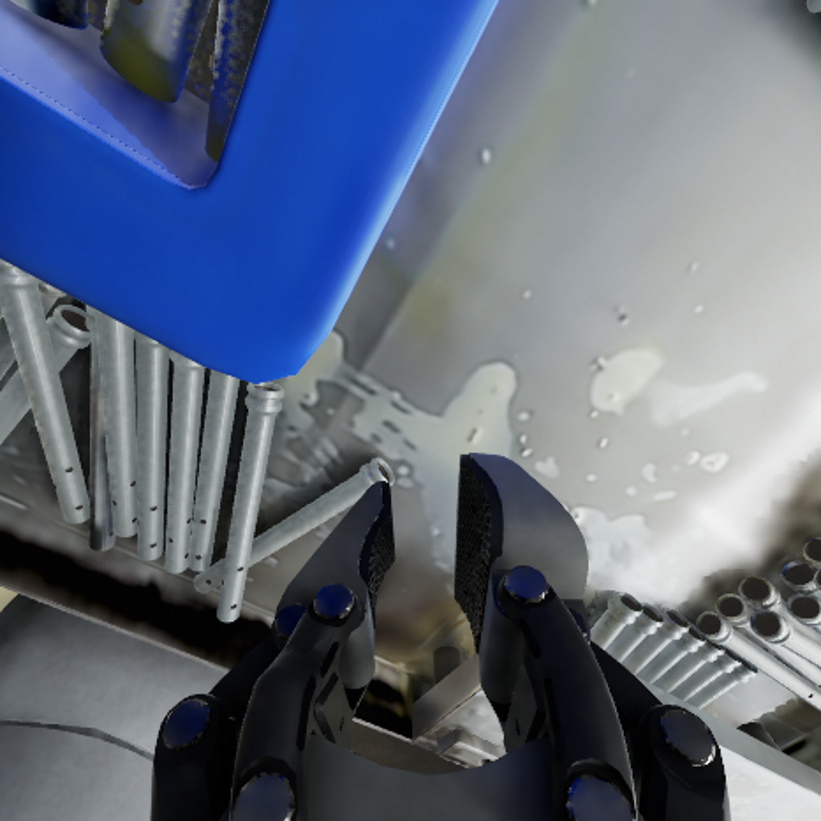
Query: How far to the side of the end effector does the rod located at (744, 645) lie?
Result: 18.1cm right.
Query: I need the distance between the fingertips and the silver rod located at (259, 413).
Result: The fingertips are 7.9cm from the silver rod located at (259, 413).
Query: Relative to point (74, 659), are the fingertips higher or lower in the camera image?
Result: In the camera image, the fingertips appear higher than point (74, 659).
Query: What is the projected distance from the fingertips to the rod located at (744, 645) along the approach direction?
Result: About 1.7cm along the axis.
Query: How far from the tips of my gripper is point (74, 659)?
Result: Close to 28.4cm.
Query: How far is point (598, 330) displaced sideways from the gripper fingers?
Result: Approximately 6.9cm right.
